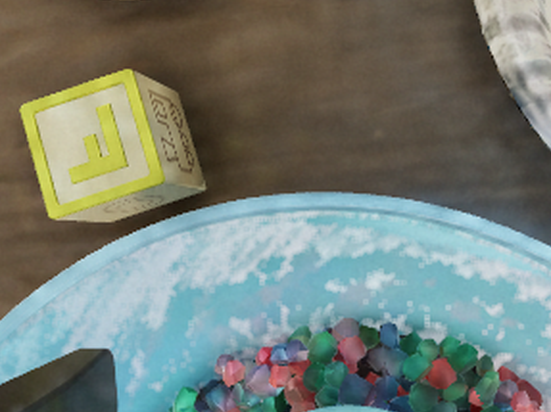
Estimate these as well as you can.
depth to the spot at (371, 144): 21.1 centimeters.
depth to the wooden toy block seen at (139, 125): 19.3 centimeters.
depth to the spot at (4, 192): 23.5 centimeters.
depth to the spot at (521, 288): 14.7 centimeters.
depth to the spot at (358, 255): 16.0 centimeters.
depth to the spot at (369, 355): 19.1 centimeters.
